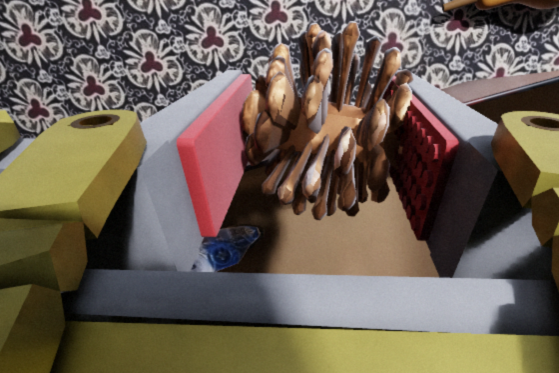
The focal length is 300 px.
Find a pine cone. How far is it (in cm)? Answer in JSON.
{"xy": [364, 146], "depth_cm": 7.4}
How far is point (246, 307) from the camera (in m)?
0.02
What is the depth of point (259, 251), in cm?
27.9
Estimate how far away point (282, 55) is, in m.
0.07
